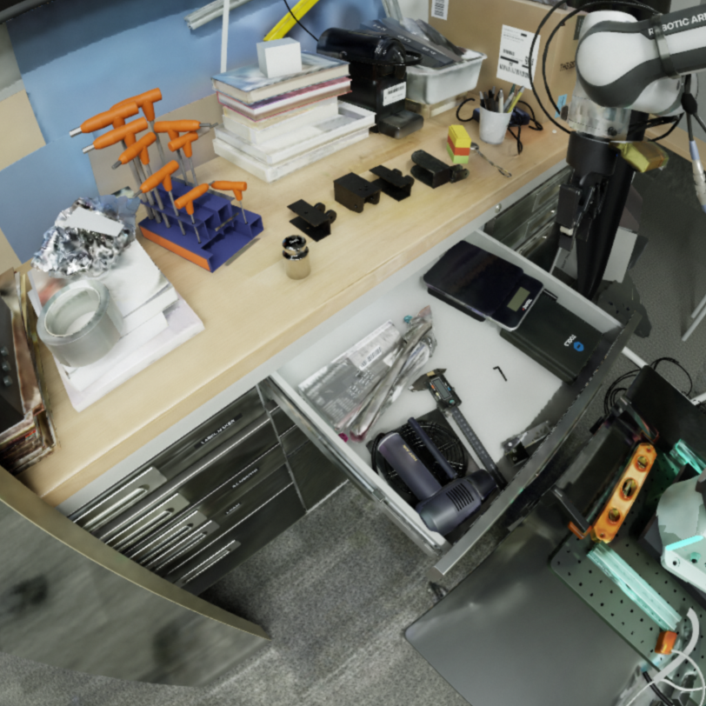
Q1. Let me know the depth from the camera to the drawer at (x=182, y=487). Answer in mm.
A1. 612 mm

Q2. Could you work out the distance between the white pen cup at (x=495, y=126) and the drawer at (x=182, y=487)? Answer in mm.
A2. 938 mm

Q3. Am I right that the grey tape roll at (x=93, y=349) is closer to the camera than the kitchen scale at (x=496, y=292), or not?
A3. yes

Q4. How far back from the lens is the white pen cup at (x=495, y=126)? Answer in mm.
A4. 840 mm

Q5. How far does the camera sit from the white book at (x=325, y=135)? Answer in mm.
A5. 790 mm

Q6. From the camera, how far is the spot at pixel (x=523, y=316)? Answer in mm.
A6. 732 mm

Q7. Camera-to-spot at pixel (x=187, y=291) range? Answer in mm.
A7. 618 mm

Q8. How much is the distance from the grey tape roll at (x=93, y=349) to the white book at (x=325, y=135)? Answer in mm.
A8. 608 mm

